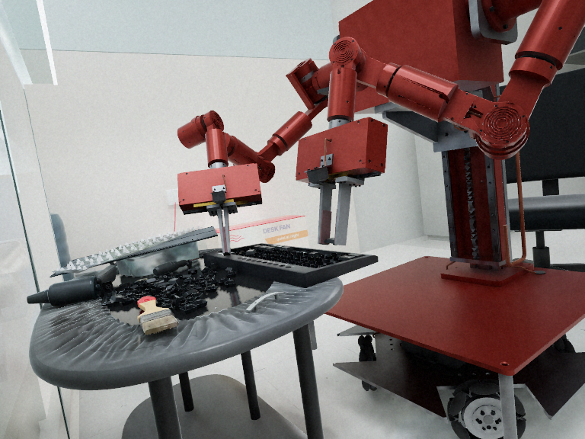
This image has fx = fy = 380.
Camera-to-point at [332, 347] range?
About 1324 mm

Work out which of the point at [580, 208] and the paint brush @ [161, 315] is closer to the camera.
The paint brush @ [161, 315]

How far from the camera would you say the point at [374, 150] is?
About 543 mm

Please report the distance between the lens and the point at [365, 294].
About 1031 mm

